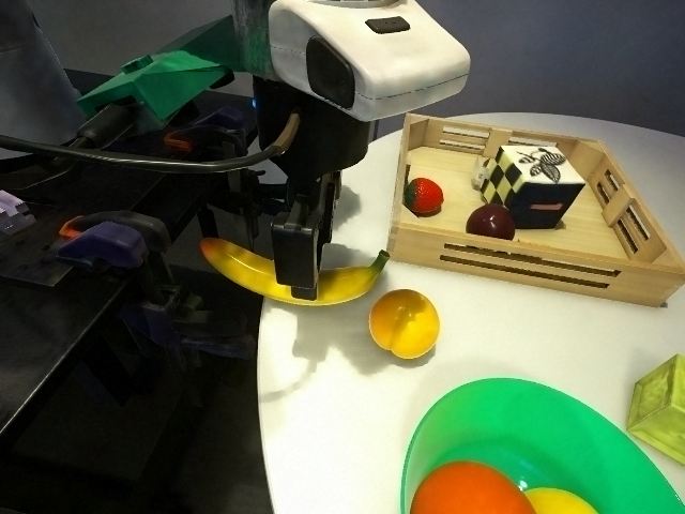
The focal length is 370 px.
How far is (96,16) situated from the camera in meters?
1.236

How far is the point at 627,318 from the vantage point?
386mm

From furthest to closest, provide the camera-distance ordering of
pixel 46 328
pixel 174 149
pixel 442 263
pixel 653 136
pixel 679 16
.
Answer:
pixel 679 16
pixel 653 136
pixel 174 149
pixel 442 263
pixel 46 328

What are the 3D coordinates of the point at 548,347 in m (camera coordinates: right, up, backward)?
(0.198, -0.087, -0.354)

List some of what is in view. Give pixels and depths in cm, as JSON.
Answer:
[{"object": "yellow orange toy fruit", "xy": [416, 332], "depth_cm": 30.1}, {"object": "yellow toy banana", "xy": [363, 276], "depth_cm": 32.8}, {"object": "red toy strawberry", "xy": [429, 200], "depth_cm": 45.7}]

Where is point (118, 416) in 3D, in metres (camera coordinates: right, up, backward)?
(-0.599, -0.425, -0.983)

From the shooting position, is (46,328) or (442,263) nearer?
(46,328)

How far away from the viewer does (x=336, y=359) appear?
1.082 feet

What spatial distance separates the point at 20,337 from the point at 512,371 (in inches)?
16.05

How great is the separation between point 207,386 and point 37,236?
721mm

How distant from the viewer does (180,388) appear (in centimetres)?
104.8

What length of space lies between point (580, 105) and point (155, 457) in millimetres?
1527

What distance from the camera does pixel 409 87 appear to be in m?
0.152

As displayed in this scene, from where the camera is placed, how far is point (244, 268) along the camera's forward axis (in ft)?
1.142

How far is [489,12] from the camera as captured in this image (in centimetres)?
103.1

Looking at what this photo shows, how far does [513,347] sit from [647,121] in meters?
1.232

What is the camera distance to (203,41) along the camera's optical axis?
0.213 meters

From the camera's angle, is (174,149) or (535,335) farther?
(174,149)
